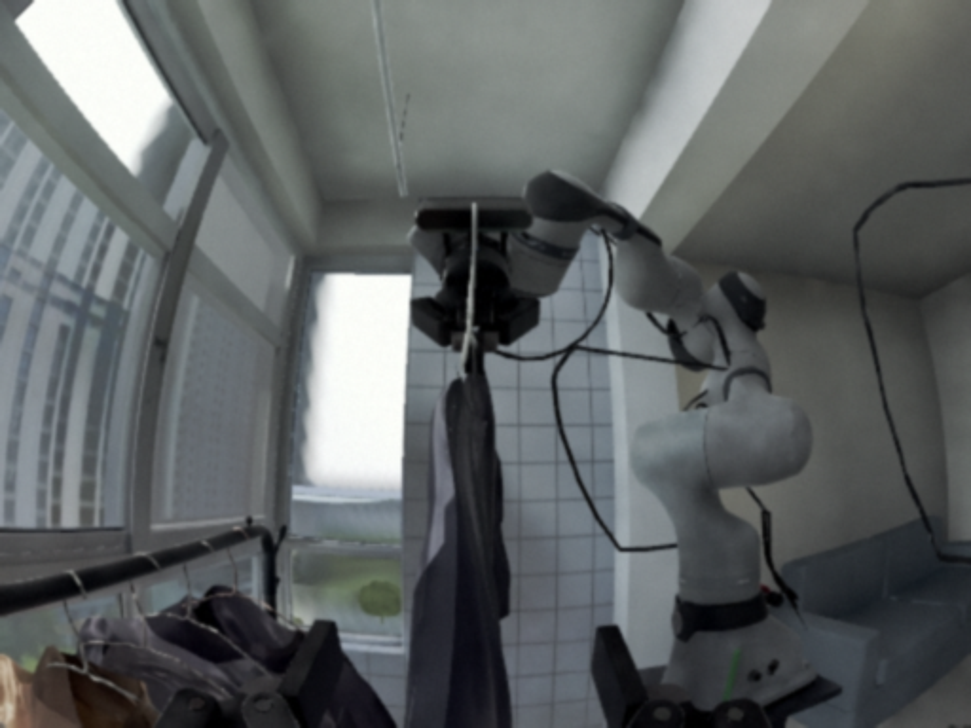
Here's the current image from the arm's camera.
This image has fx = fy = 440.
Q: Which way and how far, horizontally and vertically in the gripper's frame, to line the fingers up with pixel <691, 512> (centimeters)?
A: right by 25 and down by 12
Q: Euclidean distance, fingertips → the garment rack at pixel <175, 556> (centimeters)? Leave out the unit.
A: 43
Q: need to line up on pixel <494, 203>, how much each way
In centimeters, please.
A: right by 2 and up by 23
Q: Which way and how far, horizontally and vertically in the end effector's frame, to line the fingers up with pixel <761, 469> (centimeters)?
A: right by 32 and down by 6
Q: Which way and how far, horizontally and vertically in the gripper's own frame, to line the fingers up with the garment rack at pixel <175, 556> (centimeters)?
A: left by 34 and down by 14
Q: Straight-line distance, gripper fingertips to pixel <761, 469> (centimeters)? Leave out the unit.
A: 44
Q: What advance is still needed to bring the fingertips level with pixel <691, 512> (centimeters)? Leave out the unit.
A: 33
